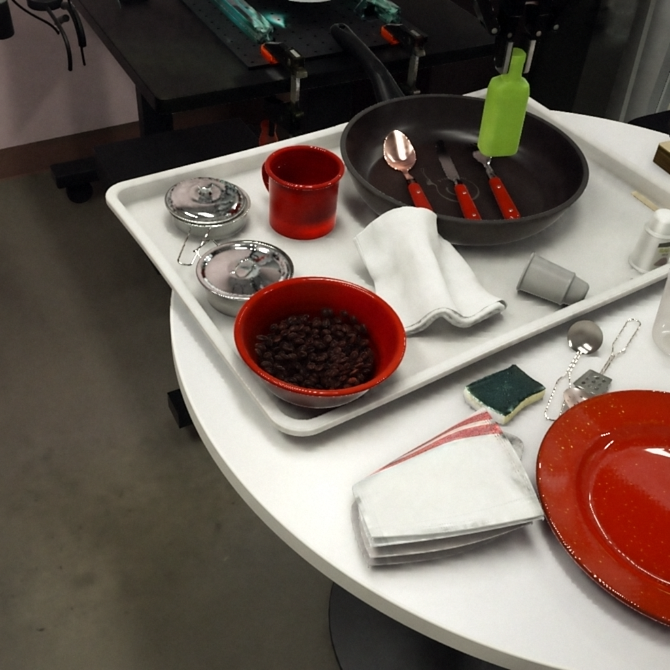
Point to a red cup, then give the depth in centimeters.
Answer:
(308, 202), 95.1 centimeters

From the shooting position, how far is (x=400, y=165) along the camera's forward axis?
1.113 meters

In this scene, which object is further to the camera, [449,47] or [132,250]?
[132,250]

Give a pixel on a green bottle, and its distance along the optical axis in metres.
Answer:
[496,116], 0.903 metres

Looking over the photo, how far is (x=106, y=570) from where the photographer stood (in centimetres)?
147.2

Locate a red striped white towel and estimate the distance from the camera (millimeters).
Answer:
(414,500), 679 millimeters

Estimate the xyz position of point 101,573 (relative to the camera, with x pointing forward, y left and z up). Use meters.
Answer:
(1.467, 0.409, -0.418)

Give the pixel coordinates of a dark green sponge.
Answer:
[509, 396]

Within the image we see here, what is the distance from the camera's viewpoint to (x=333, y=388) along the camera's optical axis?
783mm

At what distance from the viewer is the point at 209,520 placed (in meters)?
1.562

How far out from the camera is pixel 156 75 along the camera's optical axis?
1171mm

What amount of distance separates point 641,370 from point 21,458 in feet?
4.028

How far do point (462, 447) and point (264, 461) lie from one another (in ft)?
0.577

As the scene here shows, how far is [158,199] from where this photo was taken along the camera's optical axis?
1032 millimetres

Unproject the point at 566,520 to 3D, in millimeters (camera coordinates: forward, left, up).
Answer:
(698, -193, -155)

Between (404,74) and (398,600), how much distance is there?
1767 millimetres

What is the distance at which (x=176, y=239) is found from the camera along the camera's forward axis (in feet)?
3.197

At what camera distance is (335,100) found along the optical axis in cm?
134.2

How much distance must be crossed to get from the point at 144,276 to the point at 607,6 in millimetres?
1322

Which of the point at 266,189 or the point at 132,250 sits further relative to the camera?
the point at 132,250

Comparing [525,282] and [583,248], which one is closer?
[525,282]
